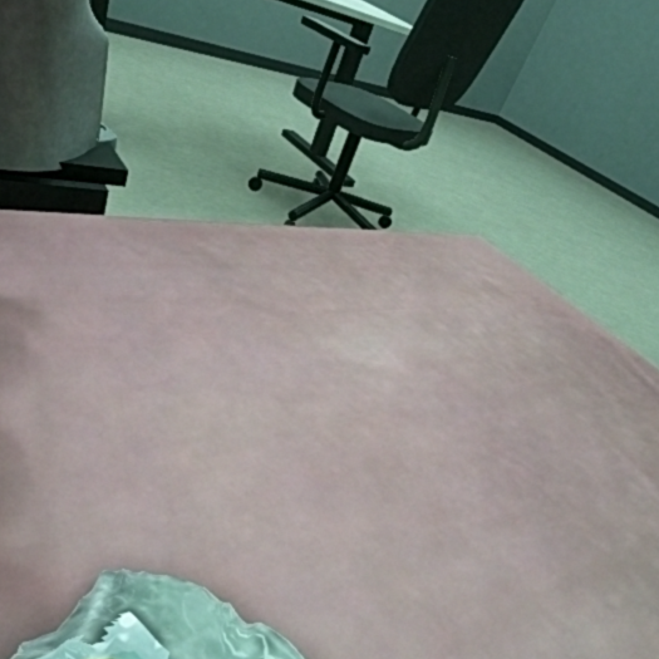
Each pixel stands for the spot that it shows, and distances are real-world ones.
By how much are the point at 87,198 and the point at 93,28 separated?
11.4cm

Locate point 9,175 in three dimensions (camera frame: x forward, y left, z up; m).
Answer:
(0.417, 0.215, 0.103)

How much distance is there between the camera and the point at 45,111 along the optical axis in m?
0.41

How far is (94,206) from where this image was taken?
452mm

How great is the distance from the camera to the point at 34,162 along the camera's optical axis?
0.41 meters

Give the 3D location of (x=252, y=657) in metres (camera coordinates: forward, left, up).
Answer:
(0.186, 0.023, -0.099)

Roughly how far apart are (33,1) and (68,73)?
5.0 centimetres

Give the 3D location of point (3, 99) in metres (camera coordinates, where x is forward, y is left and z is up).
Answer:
(0.387, 0.203, 0.142)

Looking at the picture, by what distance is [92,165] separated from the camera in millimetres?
444

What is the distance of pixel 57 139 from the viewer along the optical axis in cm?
42.3

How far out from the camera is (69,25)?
39.9 cm

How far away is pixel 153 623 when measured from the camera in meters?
0.18

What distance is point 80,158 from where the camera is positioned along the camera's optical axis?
44.6 centimetres

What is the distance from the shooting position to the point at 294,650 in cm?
19.2

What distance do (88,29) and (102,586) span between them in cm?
37.2
